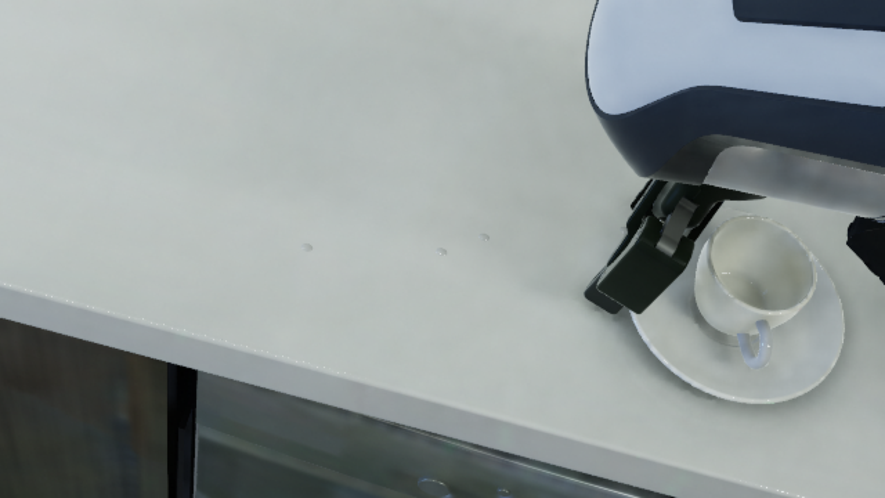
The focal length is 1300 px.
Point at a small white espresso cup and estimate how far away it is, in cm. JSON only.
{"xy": [751, 282], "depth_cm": 75.1}
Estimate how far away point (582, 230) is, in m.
0.77
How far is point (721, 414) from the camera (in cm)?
71.5
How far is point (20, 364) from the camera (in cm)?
80.3
